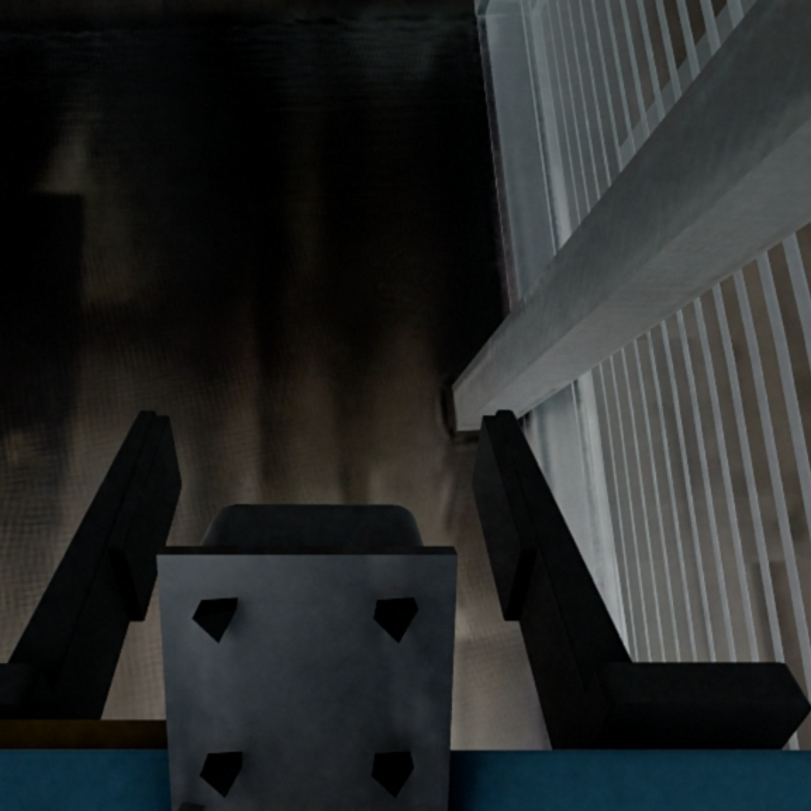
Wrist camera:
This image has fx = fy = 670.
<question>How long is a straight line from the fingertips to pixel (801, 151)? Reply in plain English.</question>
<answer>19.4 centimetres away.</answer>
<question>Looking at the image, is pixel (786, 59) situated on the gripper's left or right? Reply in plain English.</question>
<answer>Easy: right.</answer>
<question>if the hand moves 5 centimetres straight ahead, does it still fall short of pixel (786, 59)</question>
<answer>yes</answer>
